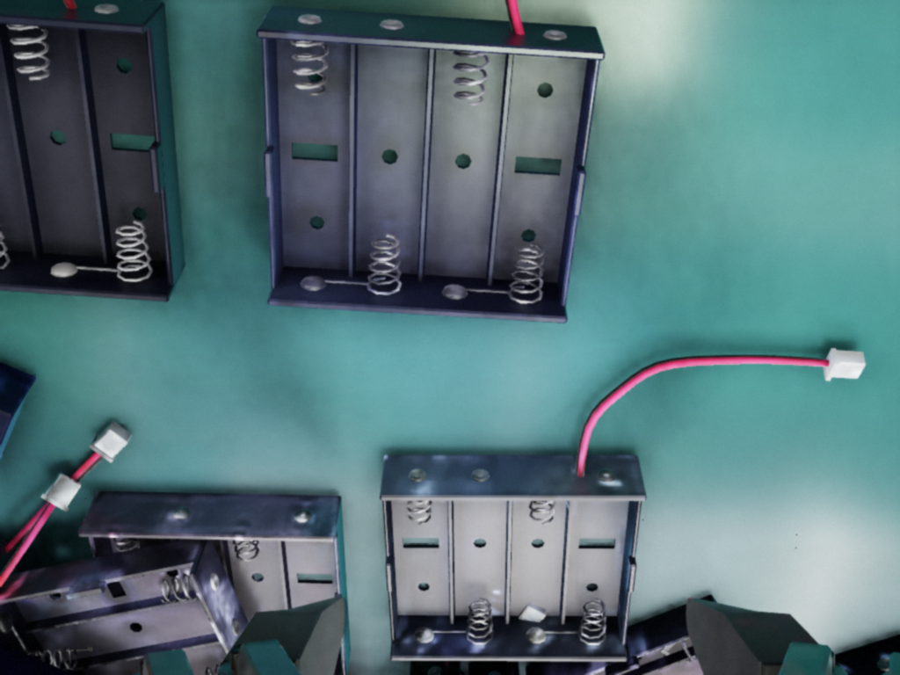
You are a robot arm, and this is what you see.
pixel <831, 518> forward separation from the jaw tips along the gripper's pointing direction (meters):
0.041
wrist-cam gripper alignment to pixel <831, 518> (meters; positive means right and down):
[0.083, -0.011]
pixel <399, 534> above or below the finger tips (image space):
above
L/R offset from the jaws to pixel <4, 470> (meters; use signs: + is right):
-0.128
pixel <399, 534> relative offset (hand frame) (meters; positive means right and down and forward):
[-0.028, -0.006, 0.042]
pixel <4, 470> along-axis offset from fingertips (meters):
0.032
